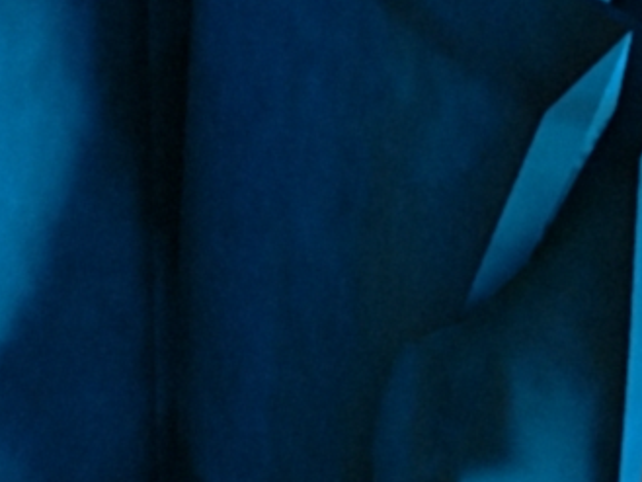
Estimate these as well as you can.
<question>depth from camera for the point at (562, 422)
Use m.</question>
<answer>around 0.086 meters</answer>
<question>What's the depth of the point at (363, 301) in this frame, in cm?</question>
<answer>around 10.3 centimeters</answer>
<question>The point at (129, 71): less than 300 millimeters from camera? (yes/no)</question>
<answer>yes</answer>
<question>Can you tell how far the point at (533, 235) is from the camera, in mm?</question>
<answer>around 86 millimeters</answer>
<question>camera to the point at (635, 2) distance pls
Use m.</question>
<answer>around 0.092 meters</answer>
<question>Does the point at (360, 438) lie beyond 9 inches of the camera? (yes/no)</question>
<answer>no</answer>
